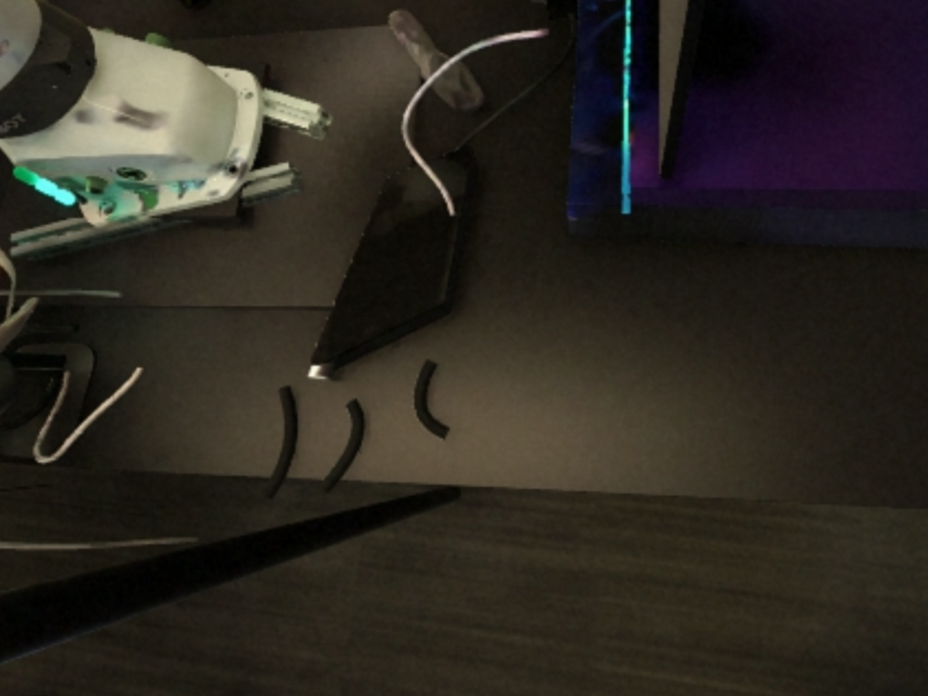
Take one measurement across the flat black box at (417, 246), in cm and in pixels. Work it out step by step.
True span ~ 20.4 cm
Endpoints: (373, 352), (459, 147)
Span in pixels = sqrt((459 - 373)**2 + (352 - 147)**2) = 222 px
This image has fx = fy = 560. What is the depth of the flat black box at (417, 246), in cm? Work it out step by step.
Depth = focal length * true span / span in pixels = 560 * 20.4 / 222 = 51.5 cm
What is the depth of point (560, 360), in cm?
48.7
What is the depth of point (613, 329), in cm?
48.8
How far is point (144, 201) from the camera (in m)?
0.539
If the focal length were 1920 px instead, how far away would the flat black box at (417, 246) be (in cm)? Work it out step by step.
Depth = focal length * true span / span in pixels = 1920 * 20.4 / 222 = 176.4 cm
